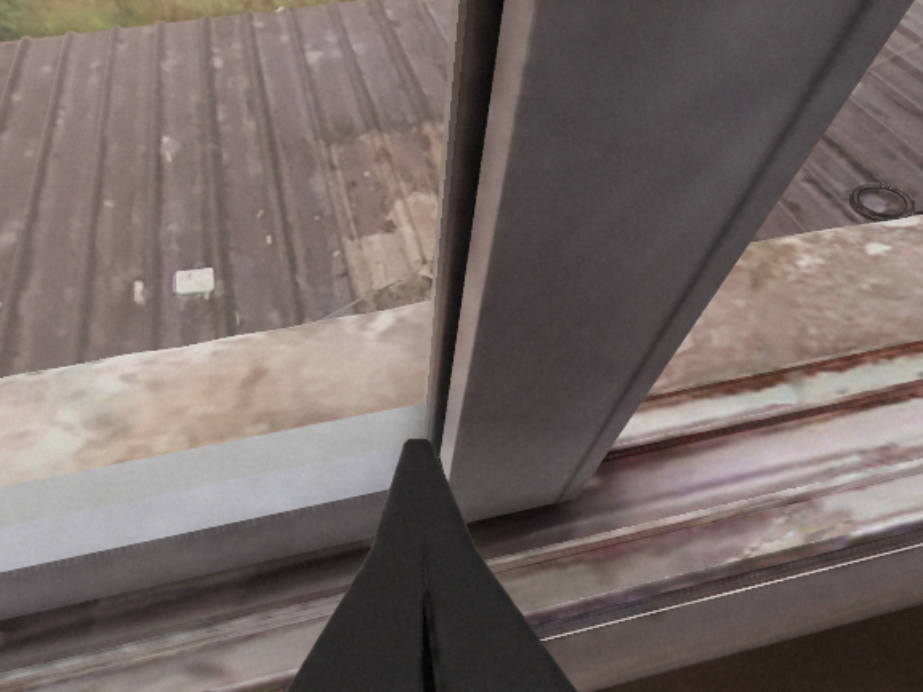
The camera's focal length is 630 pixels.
<question>fingertips to the spot at x=818, y=396 under 30 centimeters? (Y/N)</question>
<answer>Y.</answer>
<question>Tell me whether the spot at x=787, y=117 or the spot at x=217, y=566 is closer to the end effector's fingertips. Answer in a sentence.</question>
<answer>When the spot at x=787, y=117 and the spot at x=217, y=566 are compared by distance to the fingertips, the closer is the spot at x=787, y=117.</answer>
